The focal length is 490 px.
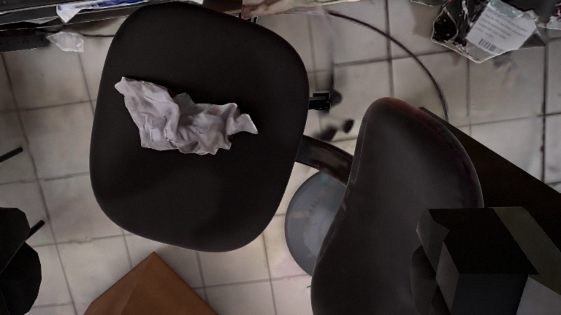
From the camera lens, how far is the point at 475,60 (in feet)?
4.222

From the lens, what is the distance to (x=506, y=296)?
60 millimetres

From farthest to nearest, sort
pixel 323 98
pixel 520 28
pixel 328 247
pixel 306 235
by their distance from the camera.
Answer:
pixel 306 235
pixel 323 98
pixel 520 28
pixel 328 247

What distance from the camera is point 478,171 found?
33.21 inches

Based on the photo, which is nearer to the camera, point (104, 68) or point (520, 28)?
point (104, 68)

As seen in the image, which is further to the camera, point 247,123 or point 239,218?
point 239,218

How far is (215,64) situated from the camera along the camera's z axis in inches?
33.90

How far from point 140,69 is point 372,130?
430 millimetres

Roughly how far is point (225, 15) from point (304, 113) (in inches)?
8.82

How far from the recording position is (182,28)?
2.766 feet

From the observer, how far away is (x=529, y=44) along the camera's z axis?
120.8 centimetres

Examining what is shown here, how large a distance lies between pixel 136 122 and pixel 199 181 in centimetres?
15.8

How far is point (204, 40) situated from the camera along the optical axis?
2.785 ft

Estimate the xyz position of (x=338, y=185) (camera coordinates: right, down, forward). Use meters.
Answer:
(0.170, 0.082, 1.422)

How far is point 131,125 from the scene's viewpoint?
89.6 cm

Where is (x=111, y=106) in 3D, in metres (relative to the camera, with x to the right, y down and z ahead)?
(-0.310, -0.094, 0.892)

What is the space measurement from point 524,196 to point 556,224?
0.322 feet
